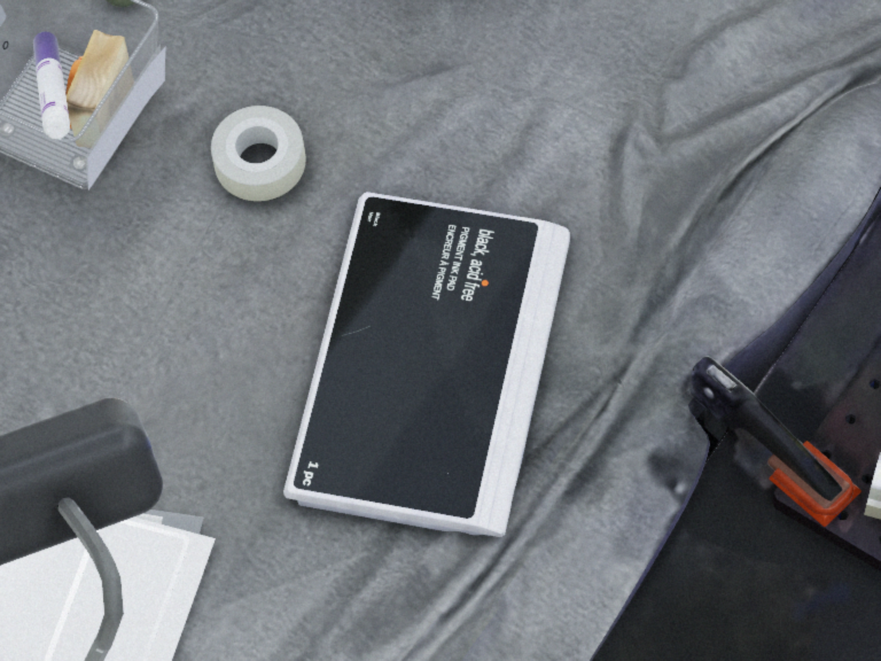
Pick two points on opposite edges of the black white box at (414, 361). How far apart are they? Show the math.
Physical size ≈ 12.3 cm
Opposite edges: (322, 341), (537, 388)
Size in the image = √((537 − 322)² + (388 − 341)²) = 220 px
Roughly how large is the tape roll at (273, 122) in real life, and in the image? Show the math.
Physical size ≈ 5.7 cm
Opposite edges: (258, 105), (258, 200)
Size in the image = 200 − 105 = 95 px
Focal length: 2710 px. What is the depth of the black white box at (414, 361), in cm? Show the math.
Distance = focal length × physical size ÷ size in the image = 2710 × 12.3 ÷ 220 = 151.5 cm
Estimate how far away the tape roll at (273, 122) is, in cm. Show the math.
Distance = focal length × physical size ÷ size in the image = 2710 × 5.7 ÷ 95 = 162.6 cm
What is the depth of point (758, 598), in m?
1.449
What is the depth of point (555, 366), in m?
1.516
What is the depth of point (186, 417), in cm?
151.1
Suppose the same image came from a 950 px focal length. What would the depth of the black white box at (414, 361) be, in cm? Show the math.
Distance = focal length × physical size ÷ size in the image = 950 × 12.3 ÷ 220 = 53.1 cm
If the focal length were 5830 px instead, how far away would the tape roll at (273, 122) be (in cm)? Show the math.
Distance = focal length × physical size ÷ size in the image = 5830 × 5.7 ÷ 95 = 349.8 cm
